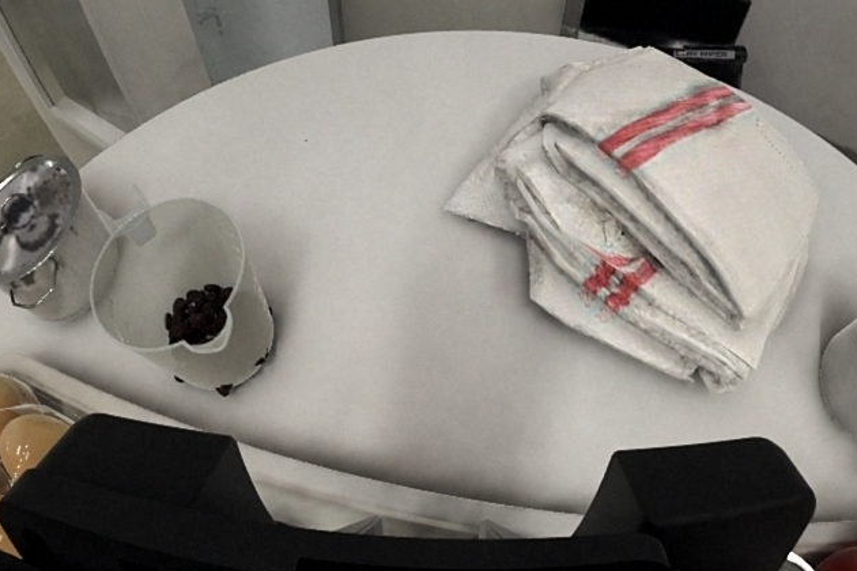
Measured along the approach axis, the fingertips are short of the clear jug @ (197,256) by 0.15 m.
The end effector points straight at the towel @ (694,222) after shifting 0.12 m right and 0.06 m up.
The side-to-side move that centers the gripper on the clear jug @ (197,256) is 0.14 m left.
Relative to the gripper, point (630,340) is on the right.
